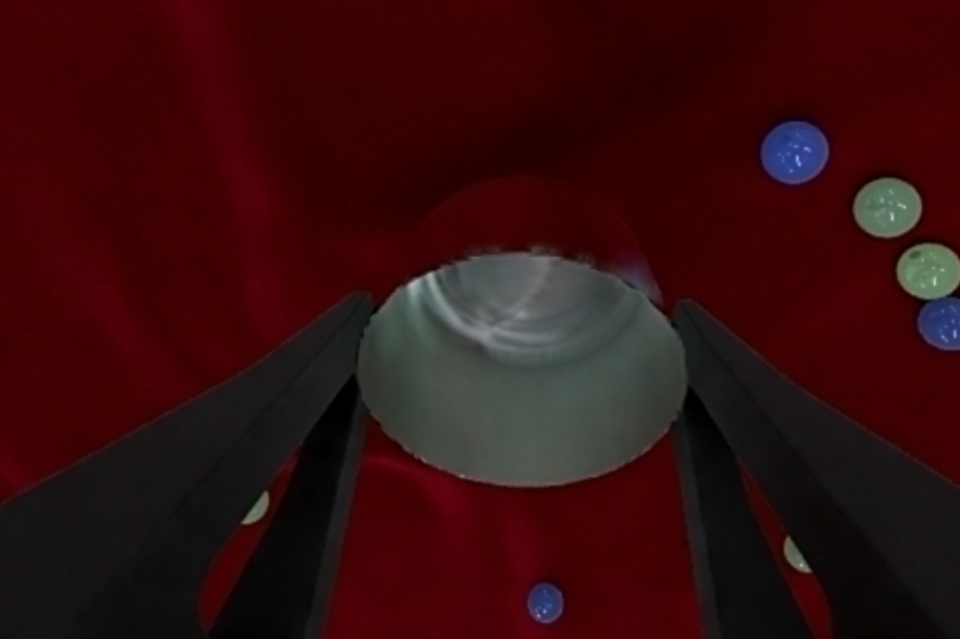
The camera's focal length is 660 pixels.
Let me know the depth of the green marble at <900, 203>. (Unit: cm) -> 14.5
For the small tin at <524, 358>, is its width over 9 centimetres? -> No.
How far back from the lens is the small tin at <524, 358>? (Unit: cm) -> 14.0
